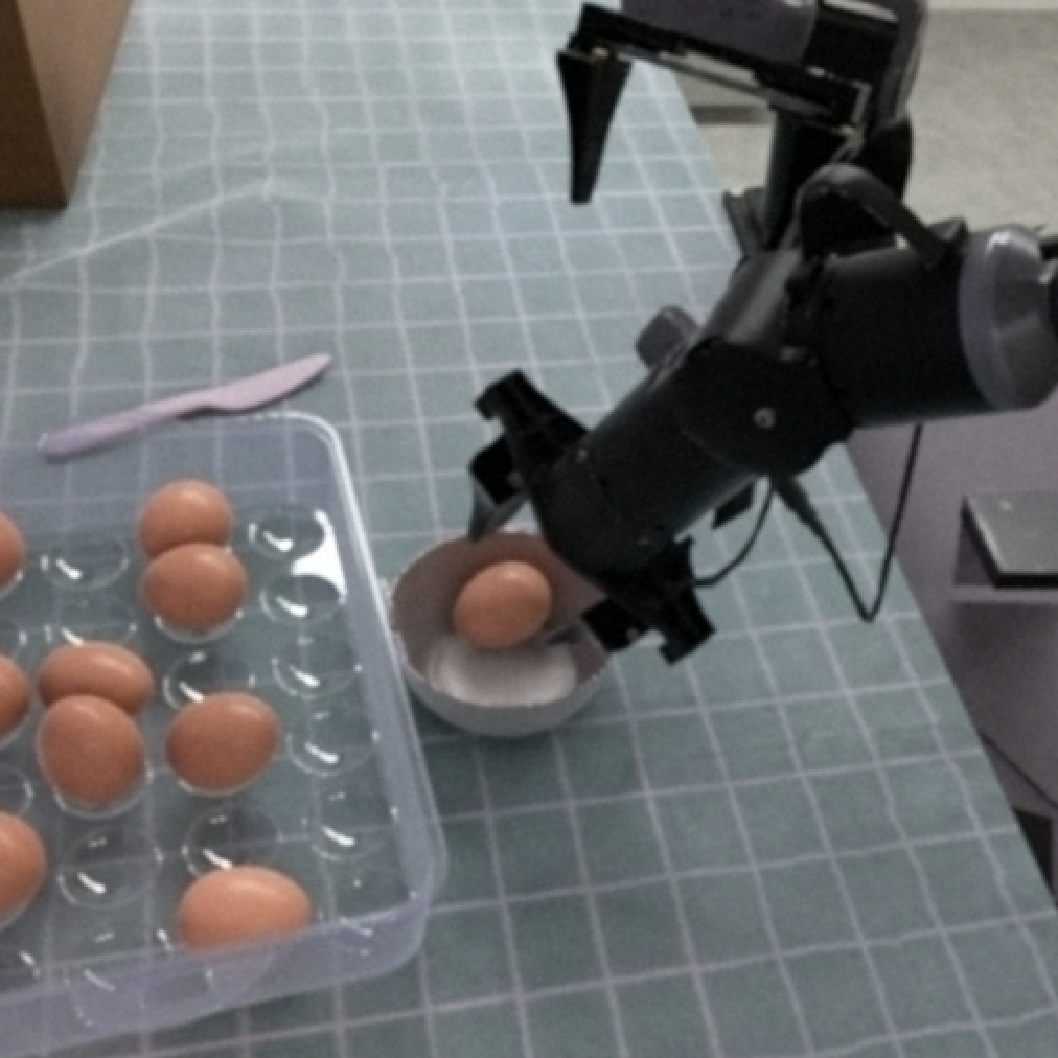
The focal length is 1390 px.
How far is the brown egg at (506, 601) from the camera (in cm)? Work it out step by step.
Physical span ≈ 5.1 cm
Opposite edges: (467, 641), (537, 571)
Apparent span = √((537 − 467)² + (641 − 571)²) = 99 px
Distance from the camera = focal length × physical span ÷ apparent span = 1390 × 5.1 ÷ 99 = 71.6 cm
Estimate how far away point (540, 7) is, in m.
1.208
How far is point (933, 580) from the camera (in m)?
1.002
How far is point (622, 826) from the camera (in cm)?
66.3
